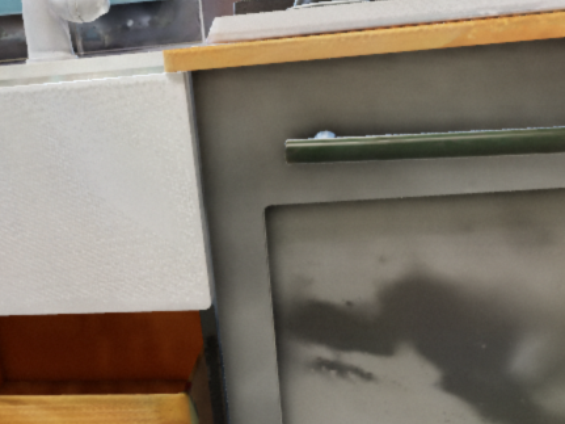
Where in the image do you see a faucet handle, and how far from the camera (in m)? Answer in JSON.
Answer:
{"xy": [89, 1], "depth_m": 0.535}

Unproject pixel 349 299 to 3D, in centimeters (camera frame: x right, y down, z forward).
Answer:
(4.4, 5.8, 40.9)

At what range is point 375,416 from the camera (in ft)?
1.410

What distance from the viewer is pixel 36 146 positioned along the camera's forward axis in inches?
14.58

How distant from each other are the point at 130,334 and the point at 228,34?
1.394 feet

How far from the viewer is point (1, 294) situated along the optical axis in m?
0.400

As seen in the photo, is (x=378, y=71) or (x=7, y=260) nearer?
(x=378, y=71)

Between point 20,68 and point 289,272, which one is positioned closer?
point 289,272

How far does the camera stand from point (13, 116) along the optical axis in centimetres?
36.6

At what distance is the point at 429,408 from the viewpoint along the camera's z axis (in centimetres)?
42.5

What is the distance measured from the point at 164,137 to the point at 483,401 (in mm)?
274

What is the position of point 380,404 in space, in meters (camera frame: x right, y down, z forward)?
(0.068, 0.133, 0.427)

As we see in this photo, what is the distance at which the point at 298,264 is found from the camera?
15.96 inches

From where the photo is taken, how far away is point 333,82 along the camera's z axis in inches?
14.43

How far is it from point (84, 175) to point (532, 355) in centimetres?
31.0

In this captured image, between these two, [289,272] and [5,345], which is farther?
[5,345]

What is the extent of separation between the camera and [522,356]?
411 millimetres

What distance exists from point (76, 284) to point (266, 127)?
0.523 ft
